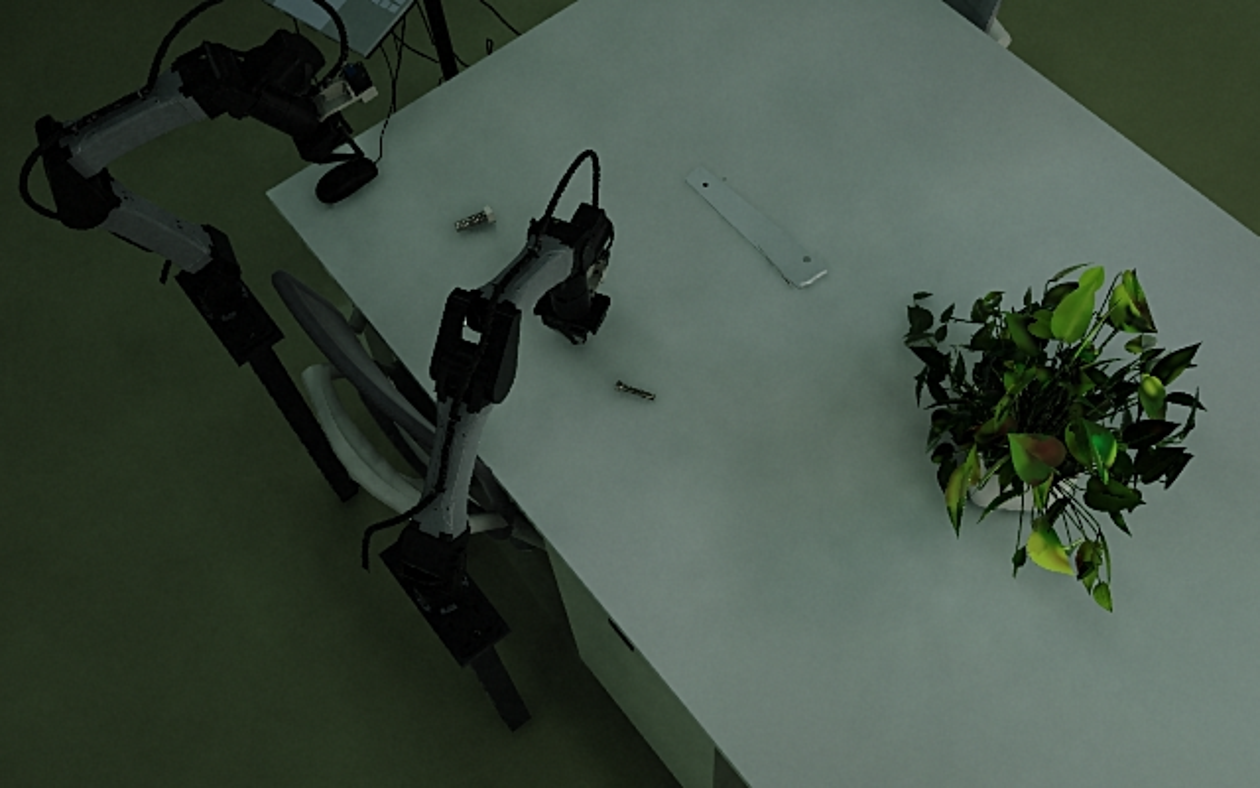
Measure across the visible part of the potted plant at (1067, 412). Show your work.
Physical size ~ 41.0 cm
Opposite edges: (1043, 297), (1108, 610)
Size in the image = sqrt((1108 - 1043)**2 + (610 - 297)**2) = 320 px
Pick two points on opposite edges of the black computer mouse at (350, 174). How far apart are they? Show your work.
Physical size ~ 11.2 cm
Opposite edges: (316, 198), (371, 161)
Size in the image = sqrt((371 - 316)**2 + (198 - 161)**2) = 66 px
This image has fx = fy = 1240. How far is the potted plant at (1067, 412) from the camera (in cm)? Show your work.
Depth = focal length * physical size / size in the image = 1240 * 41.0 / 320 = 158.9 cm
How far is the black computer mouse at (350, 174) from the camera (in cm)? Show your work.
Depth = focal length * physical size / size in the image = 1240 * 11.2 / 66 = 210.4 cm
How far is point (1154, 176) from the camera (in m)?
2.029
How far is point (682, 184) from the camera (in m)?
2.073
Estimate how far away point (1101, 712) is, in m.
1.632
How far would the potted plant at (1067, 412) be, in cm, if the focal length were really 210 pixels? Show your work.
Depth = focal length * physical size / size in the image = 210 * 41.0 / 320 = 26.9 cm
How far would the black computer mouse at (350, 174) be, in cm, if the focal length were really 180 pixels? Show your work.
Depth = focal length * physical size / size in the image = 180 * 11.2 / 66 = 30.5 cm
